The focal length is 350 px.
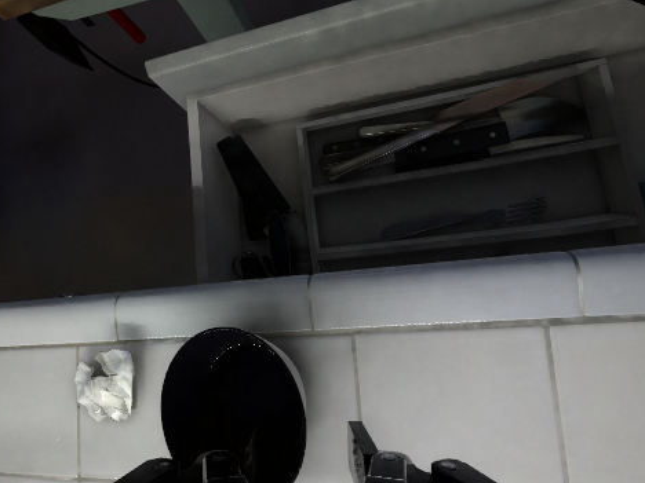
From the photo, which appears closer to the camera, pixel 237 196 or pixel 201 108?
pixel 201 108

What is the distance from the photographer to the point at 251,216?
0.407 m

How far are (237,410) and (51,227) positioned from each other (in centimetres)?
165.4

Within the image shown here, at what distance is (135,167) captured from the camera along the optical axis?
1386 mm

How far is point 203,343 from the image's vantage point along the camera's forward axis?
0.202m

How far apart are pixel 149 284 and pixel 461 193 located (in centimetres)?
123.7

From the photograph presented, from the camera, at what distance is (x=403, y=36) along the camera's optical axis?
361 millimetres

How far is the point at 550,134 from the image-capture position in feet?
1.293

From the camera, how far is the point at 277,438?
0.677 feet

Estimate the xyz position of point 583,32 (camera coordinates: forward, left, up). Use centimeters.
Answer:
(36.6, -24.0, 19.2)

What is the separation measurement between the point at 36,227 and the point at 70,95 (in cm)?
60.0

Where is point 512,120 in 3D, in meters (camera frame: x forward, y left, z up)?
(0.392, -0.194, 0.123)

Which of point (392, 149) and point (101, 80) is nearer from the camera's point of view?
point (392, 149)

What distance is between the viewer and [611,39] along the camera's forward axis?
37.9 cm

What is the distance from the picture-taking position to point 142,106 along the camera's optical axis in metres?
1.424

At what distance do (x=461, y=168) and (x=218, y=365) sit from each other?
301 millimetres

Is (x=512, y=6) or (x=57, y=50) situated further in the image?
(x=57, y=50)
